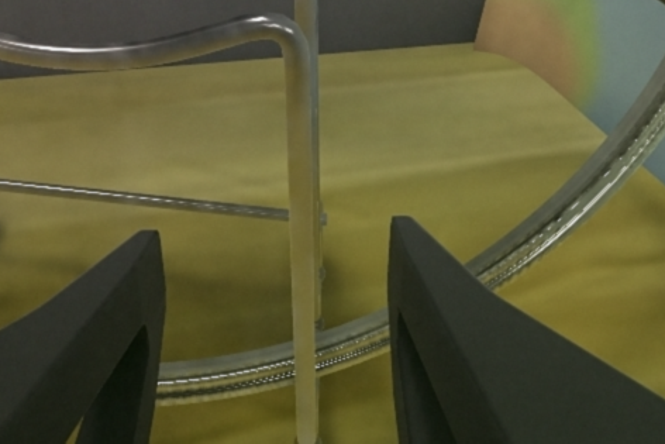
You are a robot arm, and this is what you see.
lateral/vertical alignment correction for the silver wire lid rack near (182, 47)
[1] left by 1.5 centimetres, up by 2.3 centimetres
[2] left by 1.5 centimetres, down by 2.3 centimetres
1
How far to the side of the end effector does the point at (613, 264) lie?
[1] right by 11.7 centimetres
[2] left by 11.7 centimetres
1
Give me the in-plane correction for aiming the gripper at the point at (527, 288).
[1] right by 8.1 centimetres, up by 11.7 centimetres
[2] left by 8.1 centimetres, down by 11.7 centimetres
[3] right by 8.1 centimetres, down by 11.7 centimetres
[4] left by 8.1 centimetres, up by 11.7 centimetres
3
Tell me the up/down offset of the point at (613, 264) relative to the end effector's line of sight in the wrist image.
[1] down by 12.1 centimetres
[2] up by 12.1 centimetres
1
